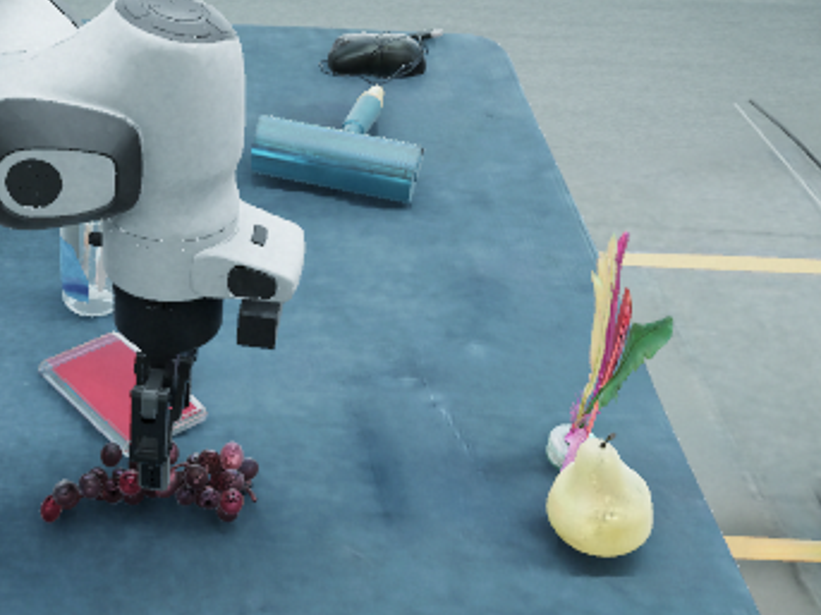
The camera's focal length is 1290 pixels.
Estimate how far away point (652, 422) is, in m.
1.101
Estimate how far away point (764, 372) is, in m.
2.396
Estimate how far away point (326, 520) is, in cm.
99.1
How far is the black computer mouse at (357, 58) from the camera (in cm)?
156.8
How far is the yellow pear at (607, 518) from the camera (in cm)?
96.4
